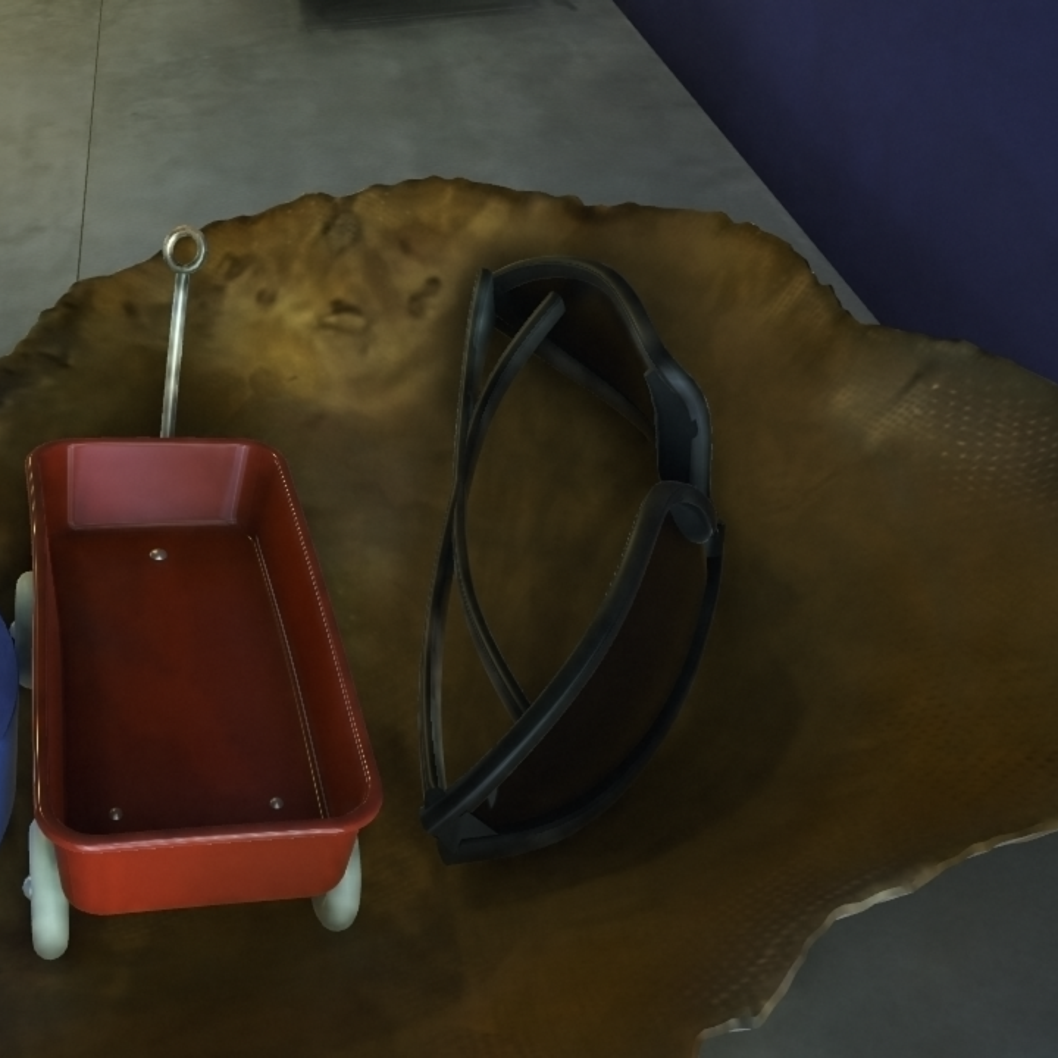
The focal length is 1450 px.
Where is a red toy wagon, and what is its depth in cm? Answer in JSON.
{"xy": [200, 766], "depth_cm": 22.9}
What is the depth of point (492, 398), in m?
0.292
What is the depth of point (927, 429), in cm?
26.8
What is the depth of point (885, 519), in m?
0.261
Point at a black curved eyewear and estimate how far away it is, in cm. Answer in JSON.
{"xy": [569, 751], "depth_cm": 23.1}
